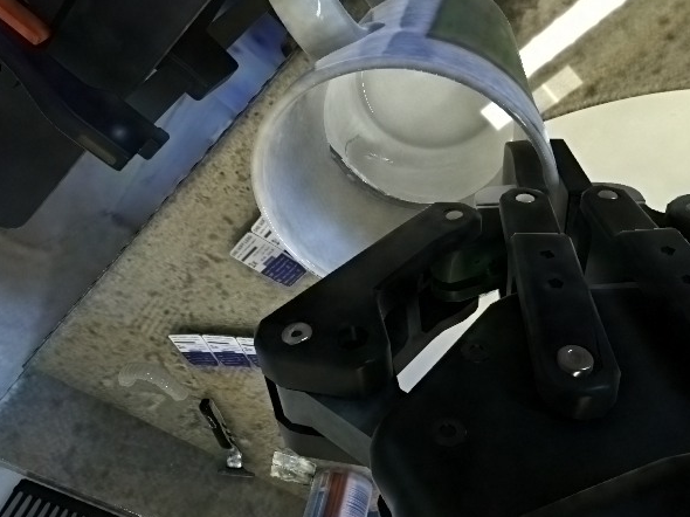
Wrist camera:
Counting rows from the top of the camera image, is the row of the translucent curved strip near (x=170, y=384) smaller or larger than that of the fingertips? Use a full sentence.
The row number is larger for the translucent curved strip near (x=170, y=384).
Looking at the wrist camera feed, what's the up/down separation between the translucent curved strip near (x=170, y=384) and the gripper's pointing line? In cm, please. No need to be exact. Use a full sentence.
Viewed through the wrist-mounted camera, the translucent curved strip near (x=170, y=384) is displaced vertically from the gripper's boresight by 30cm down.
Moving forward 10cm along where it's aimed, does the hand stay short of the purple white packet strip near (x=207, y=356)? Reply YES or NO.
YES
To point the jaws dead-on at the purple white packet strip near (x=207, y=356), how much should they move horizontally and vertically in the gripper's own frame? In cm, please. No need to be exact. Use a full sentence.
Pointing the fingers straight at the purple white packet strip near (x=207, y=356) calls for a shift of 21cm left and 24cm down.
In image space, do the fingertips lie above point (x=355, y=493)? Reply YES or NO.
YES.
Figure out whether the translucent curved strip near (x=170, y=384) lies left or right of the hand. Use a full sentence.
To grasp the translucent curved strip near (x=170, y=384), the jaws have to slide left.
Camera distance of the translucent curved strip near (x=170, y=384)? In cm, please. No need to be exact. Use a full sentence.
The distance between the lens and the translucent curved strip near (x=170, y=384) is 47cm.
